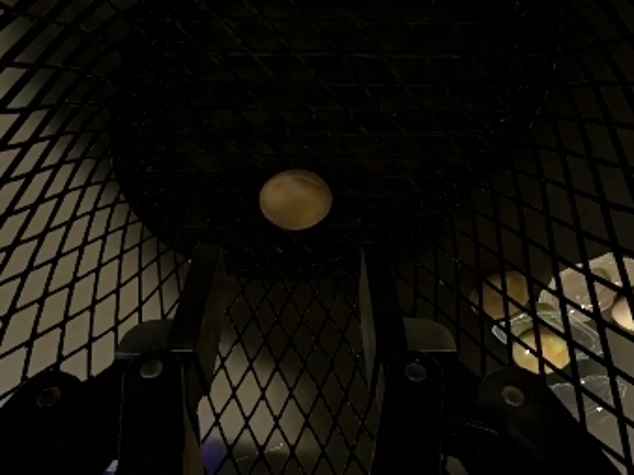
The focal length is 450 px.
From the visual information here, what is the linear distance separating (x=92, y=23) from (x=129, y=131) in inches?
1.24

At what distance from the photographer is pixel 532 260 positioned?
18.6cm

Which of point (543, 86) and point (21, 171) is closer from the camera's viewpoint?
point (543, 86)

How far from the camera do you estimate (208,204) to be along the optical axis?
16.3 centimetres

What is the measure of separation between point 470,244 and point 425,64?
8.2cm

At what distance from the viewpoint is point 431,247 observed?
18.0cm

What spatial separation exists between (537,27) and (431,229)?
75 millimetres

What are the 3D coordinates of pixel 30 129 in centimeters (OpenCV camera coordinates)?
(-8.9, -3.4, 13.8)

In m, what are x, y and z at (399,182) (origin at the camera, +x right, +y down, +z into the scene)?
(0.028, -0.019, 0.154)

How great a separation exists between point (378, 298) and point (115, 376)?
6.4 centimetres

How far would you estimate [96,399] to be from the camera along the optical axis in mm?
96

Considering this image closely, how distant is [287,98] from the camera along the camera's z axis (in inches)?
5.10

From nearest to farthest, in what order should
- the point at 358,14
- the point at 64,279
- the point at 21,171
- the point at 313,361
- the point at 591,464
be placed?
the point at 591,464, the point at 358,14, the point at 21,171, the point at 64,279, the point at 313,361

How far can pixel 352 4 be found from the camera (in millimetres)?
110

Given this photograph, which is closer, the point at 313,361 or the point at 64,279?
the point at 64,279

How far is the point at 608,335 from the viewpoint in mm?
232

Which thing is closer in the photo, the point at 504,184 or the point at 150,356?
the point at 150,356

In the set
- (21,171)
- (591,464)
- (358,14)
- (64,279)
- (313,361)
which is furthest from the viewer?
(313,361)

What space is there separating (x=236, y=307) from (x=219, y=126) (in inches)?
4.04

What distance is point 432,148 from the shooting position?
0.143 meters

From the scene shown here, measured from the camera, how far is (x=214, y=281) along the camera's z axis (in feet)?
0.402

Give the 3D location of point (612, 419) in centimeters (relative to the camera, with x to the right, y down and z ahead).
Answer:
(20.4, 12.6, 32.0)

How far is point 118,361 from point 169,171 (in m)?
0.067
